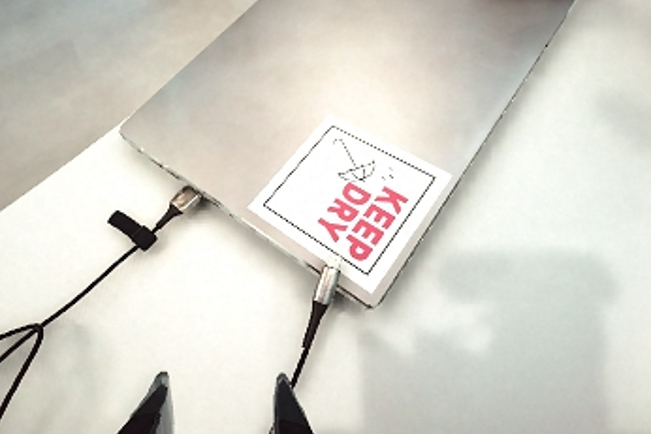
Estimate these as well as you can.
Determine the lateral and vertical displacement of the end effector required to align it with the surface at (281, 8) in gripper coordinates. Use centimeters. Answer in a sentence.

To line the gripper up with the surface at (281, 8) in its own frame, it should move 2.7 cm to the right and 12.1 cm up.

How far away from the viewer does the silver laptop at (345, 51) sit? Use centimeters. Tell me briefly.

30.9 cm or so.

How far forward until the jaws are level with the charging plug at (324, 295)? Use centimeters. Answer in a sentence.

The charging plug at (324, 295) is 10.5 cm ahead.

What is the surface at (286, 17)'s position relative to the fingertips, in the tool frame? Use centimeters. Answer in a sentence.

Travel 3.1 cm to the right, 11.2 cm up and 29.0 cm forward.

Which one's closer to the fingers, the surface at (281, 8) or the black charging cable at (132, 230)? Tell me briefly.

The nearer one: the black charging cable at (132, 230).

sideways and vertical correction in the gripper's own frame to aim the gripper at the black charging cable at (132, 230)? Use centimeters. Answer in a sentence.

To center the black charging cable at (132, 230) on the tool axis, the gripper moves 8.0 cm to the left and 3.5 cm down.

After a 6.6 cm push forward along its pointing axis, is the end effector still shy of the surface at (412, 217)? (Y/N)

Y

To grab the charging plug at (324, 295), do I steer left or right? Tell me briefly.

Right, I think.

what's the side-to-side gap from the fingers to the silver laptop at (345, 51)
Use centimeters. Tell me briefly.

About 7.5 cm to the right, I think.

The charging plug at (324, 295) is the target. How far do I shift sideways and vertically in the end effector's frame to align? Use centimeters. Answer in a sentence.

The alignment correction needed for the charging plug at (324, 295) in gripper coordinates is 4.3 cm to the right and 4.1 cm down.

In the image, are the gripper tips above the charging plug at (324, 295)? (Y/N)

N.

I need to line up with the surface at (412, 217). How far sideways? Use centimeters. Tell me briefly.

Should be 9.7 cm to the right.

